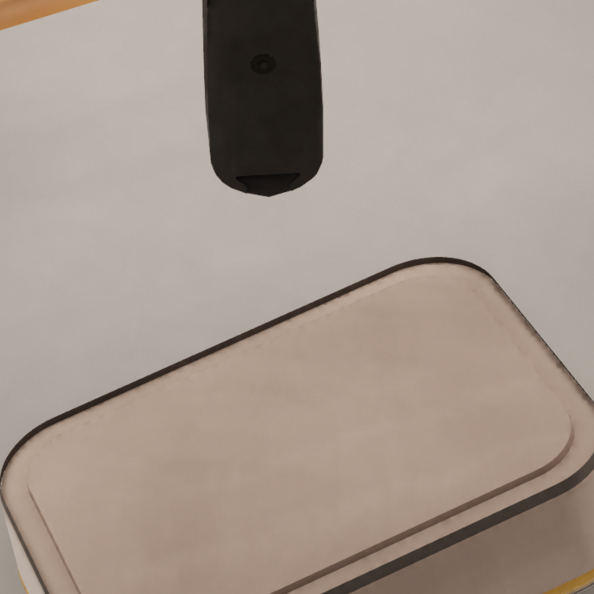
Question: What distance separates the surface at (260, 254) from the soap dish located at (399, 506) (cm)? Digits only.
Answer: 17.6

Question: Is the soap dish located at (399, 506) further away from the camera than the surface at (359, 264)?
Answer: no

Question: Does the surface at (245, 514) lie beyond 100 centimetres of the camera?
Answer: no

